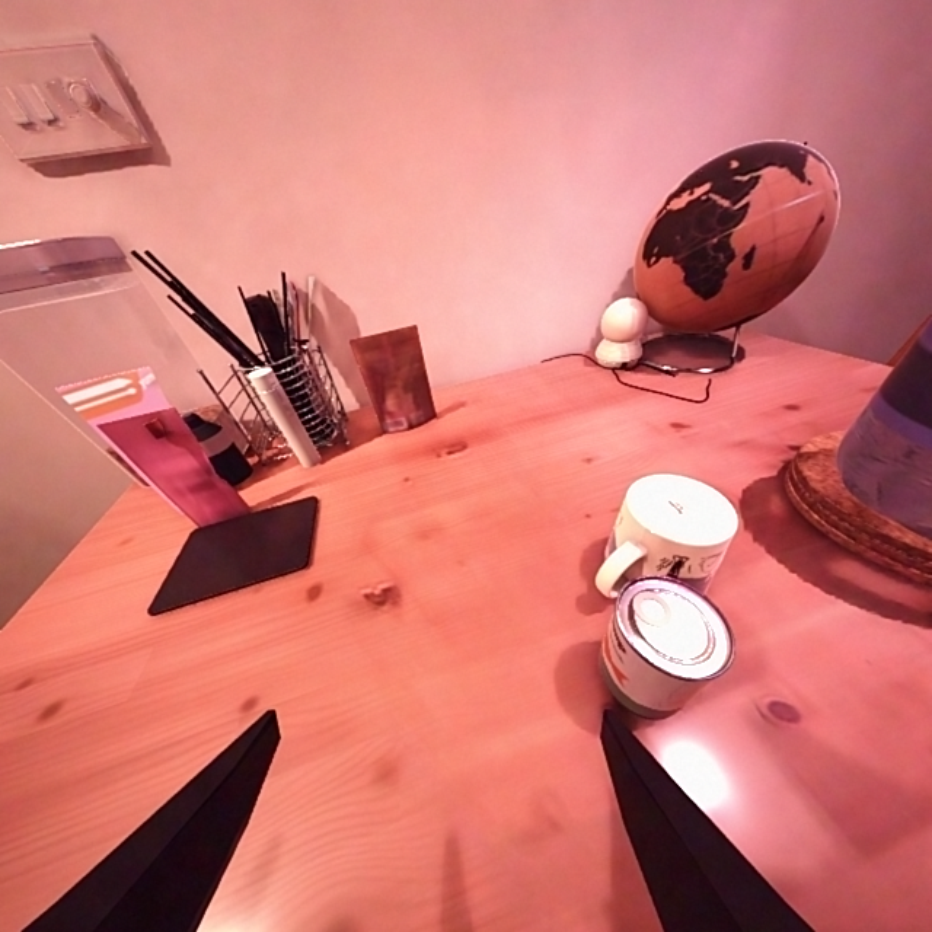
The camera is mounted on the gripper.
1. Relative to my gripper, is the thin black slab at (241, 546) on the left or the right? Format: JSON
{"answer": "left"}
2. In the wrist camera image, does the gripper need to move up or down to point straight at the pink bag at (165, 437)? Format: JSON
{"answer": "up"}
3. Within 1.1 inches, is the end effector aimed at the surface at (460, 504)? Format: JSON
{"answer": false}
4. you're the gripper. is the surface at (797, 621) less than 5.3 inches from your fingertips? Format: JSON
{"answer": false}
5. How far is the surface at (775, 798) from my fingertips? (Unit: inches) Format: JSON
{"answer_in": 8.9}
